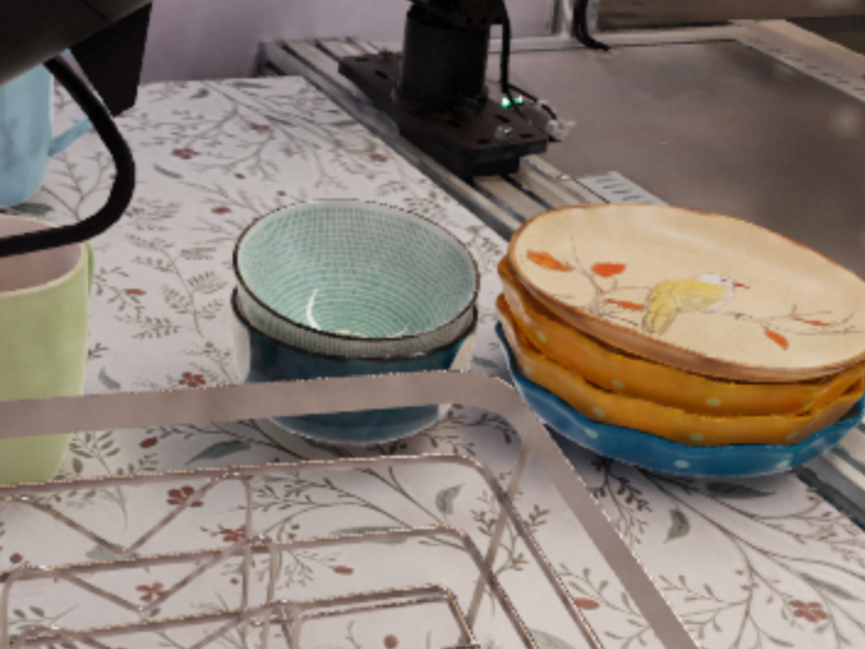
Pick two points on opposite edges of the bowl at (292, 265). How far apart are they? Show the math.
Real size ≈ 11.2 cm
Edge pixels: (235, 277), (480, 277)
Size in the image = 480 - 235 = 245 px
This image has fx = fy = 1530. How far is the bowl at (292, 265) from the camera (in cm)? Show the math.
Depth = focal length × real size / size in the image = 1530 × 11.2 / 245 = 69.9 cm
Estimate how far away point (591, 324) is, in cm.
70.9
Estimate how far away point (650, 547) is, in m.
0.68
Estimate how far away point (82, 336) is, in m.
0.64
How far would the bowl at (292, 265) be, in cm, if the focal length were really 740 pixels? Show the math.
Depth = focal length × real size / size in the image = 740 × 11.2 / 245 = 33.8 cm
